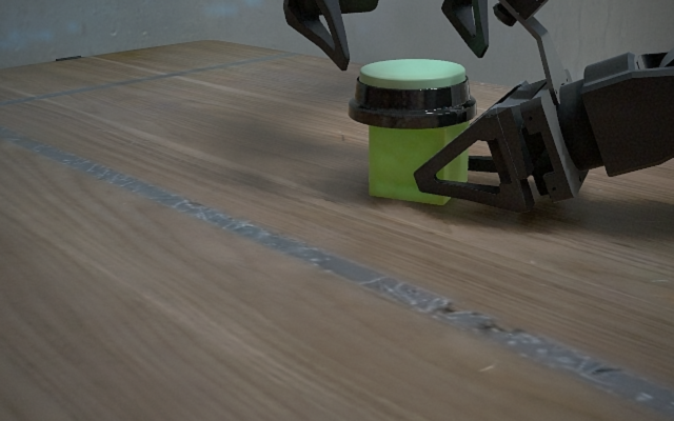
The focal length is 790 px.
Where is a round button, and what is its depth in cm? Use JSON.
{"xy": [449, 96], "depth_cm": 51.5}
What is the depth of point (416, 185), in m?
0.537
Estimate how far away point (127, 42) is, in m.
1.203
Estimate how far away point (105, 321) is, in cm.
38.9
